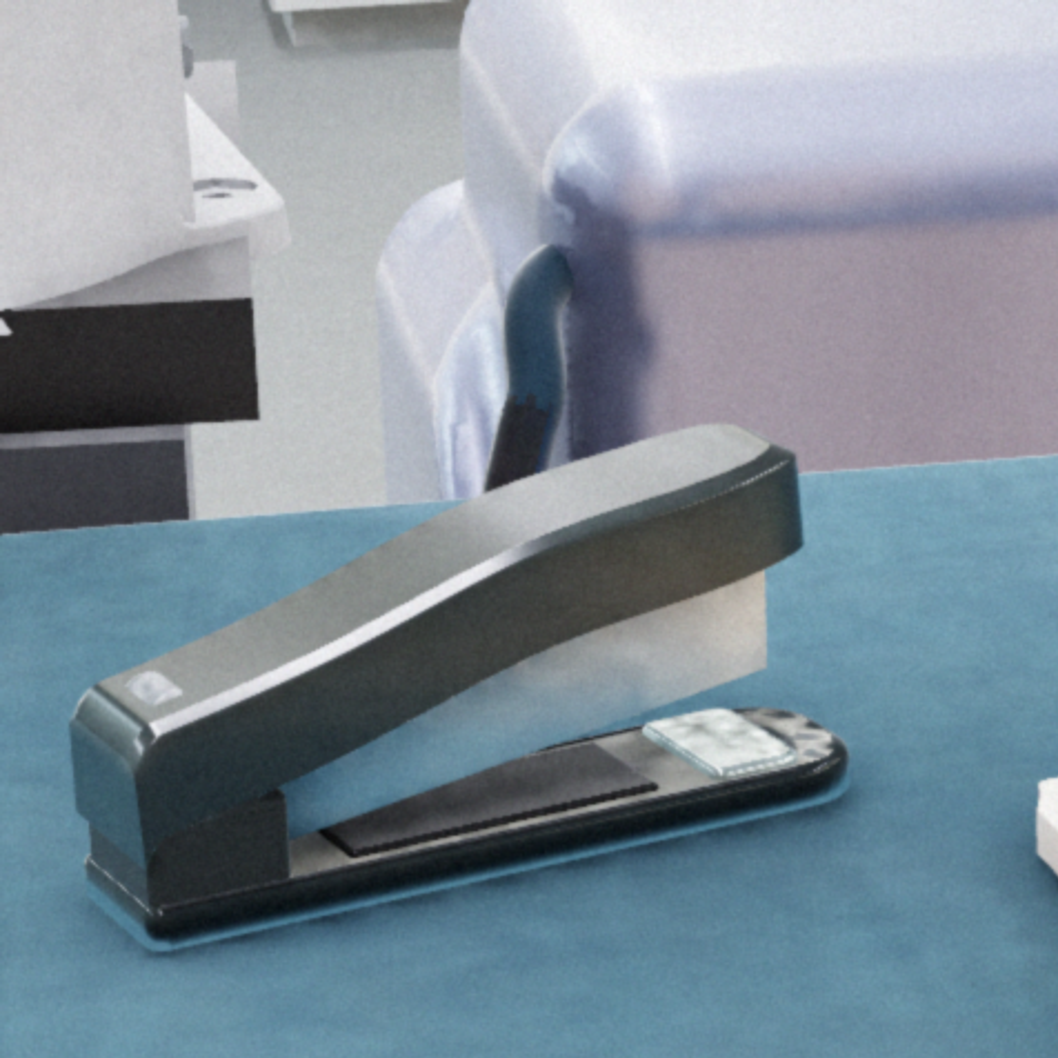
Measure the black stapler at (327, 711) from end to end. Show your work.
Physical size ≈ 11.3 cm
Edges: (73, 768), (766, 613)
Apparent size = √((766 - 73)² + (768 - 613)²) = 710 px
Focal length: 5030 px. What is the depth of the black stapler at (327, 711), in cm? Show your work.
Depth = focal length × physical size / apparent size = 5030 × 11.3 / 710 = 80.1 cm
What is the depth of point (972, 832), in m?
0.79
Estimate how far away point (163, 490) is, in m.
1.00
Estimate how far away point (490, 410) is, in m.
1.22
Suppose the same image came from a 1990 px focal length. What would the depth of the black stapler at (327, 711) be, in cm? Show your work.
Depth = focal length × physical size / apparent size = 1990 × 11.3 / 710 = 31.7 cm
